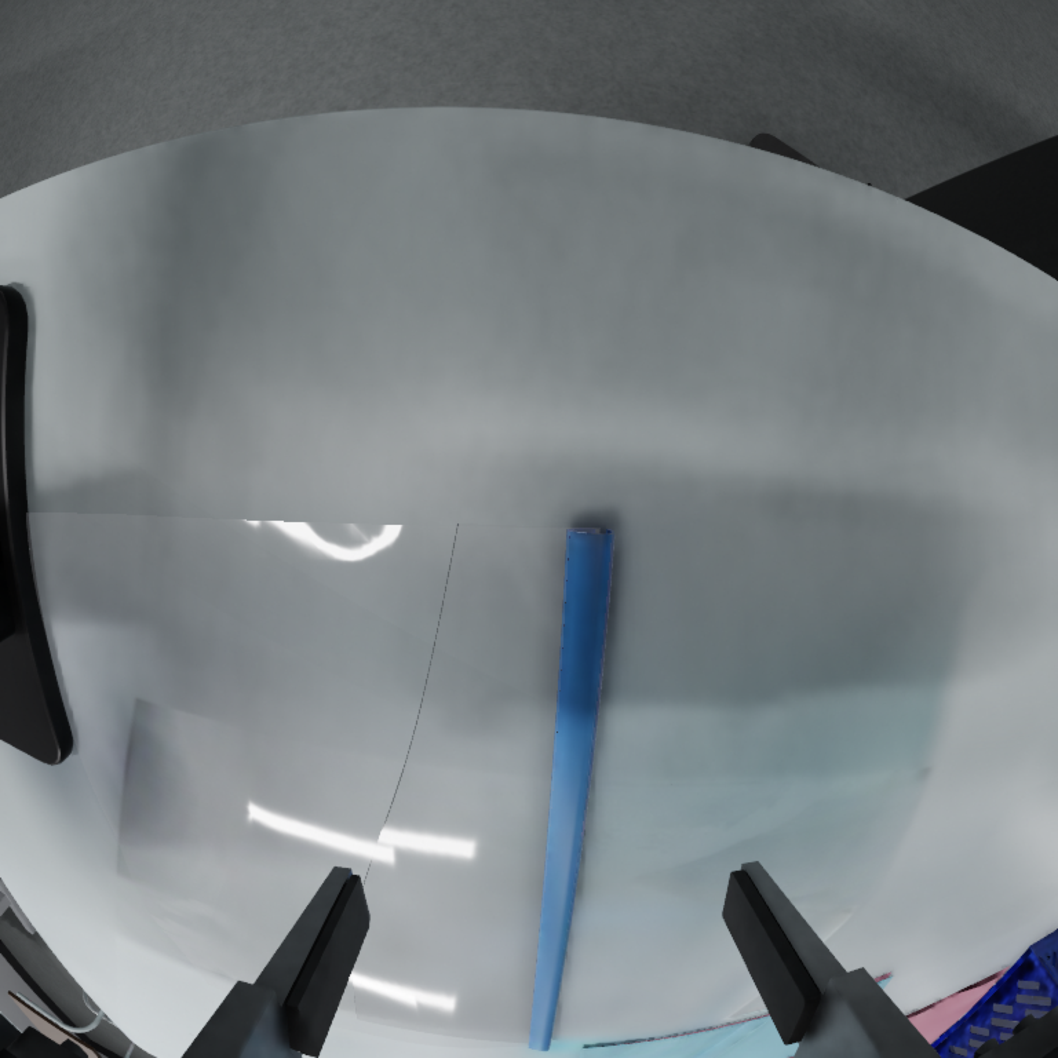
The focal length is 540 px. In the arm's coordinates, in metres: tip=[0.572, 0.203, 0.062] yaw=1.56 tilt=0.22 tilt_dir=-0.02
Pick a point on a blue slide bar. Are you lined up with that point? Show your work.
Blue slide bar: pixel (575, 685)
Going straight down, the gripper lands at: (543, 744)
Error right in the image ≈ 0.009 m
Error up in the image ≈ 0.022 m
Image right, in the arm's axes = (cos(yaw), sin(yaw)) = (cos(1.56), sin(1.56)) = (0.011, 1.000)
Image up, in the arm's axes = (-sin(yaw), cos(yaw)) = (-1.000, 0.011)
Move = error right · image right + error up · image up = 0.009 · (0.011, 1.000) + 0.022 · (-1.000, 0.011) = (-0.022, 0.009) m
Target = tip + move = (0.572, 0.203) + (-0.022, 0.009) = (0.550, 0.212) m
Distance to move = √((-0.022)² + 0.009²) = 0.024 m
Lined up (within 0.02 m)? 0.024 ≥ 0.02, so no
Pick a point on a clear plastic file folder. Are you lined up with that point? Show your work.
Clear plastic file folder: pixel (386, 718)
Going straight down, the gripper lands at: (543, 744)
Error right in the image ≈ -0.047 m
Error up in the image ≈ 0.012 m
Image right, in the arm's axes = (cos(yaw), sin(yaw)) = (cos(1.56), sin(1.56)) = (0.011, 1.000)
Image up, in the arm's axes = (-sin(yaw), cos(yaw)) = (-1.000, 0.011)
Move = error right · image right + error up · image up = -0.047 · (0.011, 1.000) + 0.012 · (-1.000, 0.011) = (-0.013, -0.047) m
Target = tip + move = (0.572, 0.203) + (-0.013, -0.047) = (0.559, 0.156) m
Distance to move = √((-0.013)² + (-0.047)²) = 0.049 m
Lined up (within 0.02 m)? 0.049 ≥ 0.02, so no
